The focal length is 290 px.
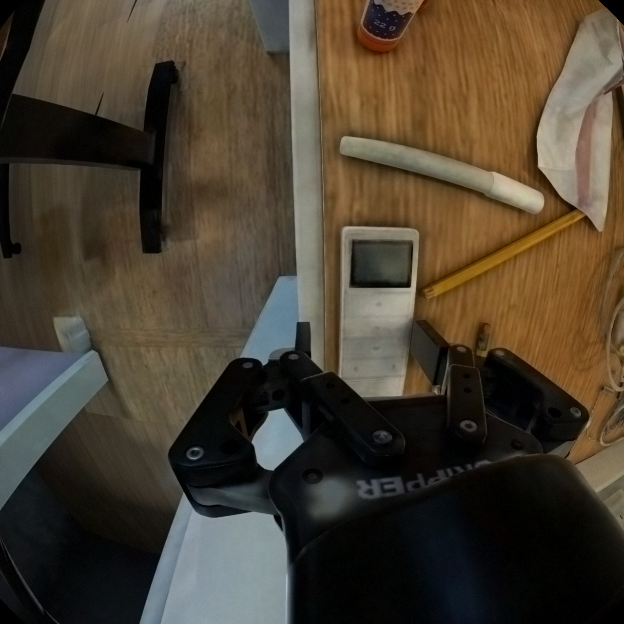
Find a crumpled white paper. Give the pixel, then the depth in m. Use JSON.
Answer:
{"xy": [570, 133], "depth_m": 0.124}

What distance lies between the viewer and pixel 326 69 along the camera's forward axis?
0.425ft

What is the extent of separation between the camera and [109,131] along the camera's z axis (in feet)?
1.561

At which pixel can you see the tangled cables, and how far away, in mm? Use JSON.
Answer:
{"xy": [621, 358], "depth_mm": 147}

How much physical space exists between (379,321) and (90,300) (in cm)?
121.9

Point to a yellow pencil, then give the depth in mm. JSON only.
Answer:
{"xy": [458, 279], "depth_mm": 165}

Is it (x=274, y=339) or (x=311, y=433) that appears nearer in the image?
(x=311, y=433)

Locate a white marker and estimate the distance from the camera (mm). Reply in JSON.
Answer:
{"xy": [414, 156], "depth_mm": 135}

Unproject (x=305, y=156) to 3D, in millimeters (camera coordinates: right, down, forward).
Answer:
(-4, -93, 157)

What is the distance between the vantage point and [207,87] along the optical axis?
27.58 inches

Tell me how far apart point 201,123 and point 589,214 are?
0.978 metres

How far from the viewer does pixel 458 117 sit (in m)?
0.138

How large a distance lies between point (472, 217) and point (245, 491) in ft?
0.613

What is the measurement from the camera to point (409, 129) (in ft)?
0.468

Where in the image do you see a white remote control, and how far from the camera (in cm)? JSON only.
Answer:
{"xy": [367, 329], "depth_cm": 16.9}

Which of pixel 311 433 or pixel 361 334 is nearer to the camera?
pixel 311 433

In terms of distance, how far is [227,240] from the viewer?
88.6cm

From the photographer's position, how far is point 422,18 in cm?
11.1

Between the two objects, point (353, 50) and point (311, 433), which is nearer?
point (311, 433)

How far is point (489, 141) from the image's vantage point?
0.142 metres

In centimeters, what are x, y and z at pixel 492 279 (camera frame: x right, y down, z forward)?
(12.5, -2.3, 17.4)

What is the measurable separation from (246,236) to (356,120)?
78.7 centimetres
